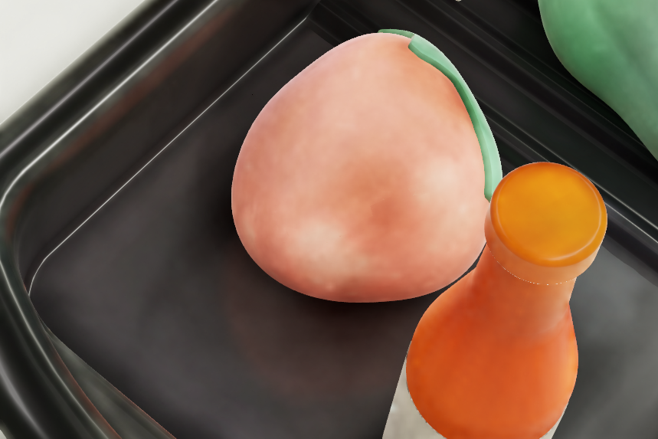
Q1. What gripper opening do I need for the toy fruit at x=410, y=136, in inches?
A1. Approximately 2.1 in.

